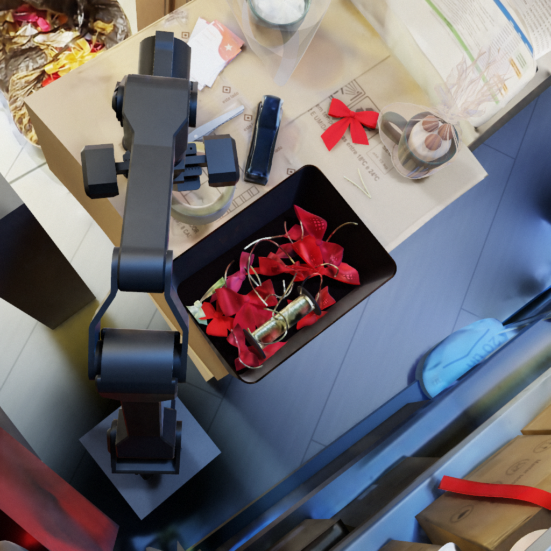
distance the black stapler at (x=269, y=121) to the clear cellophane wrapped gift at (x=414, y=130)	0.211 meters.
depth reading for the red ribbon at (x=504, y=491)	0.870 meters.
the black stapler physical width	0.039 meters.
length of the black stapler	0.134 meters.
